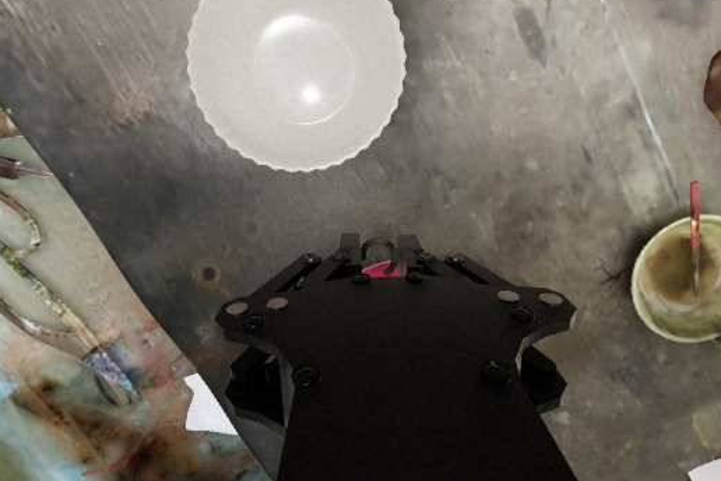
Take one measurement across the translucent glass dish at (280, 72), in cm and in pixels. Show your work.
True size ≈ 9.4 cm
Edges: (187, 58), (404, 58)
Apparent size = 404 - 187 = 217 px
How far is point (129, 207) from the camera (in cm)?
20.7
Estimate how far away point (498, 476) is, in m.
0.055
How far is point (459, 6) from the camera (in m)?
0.198
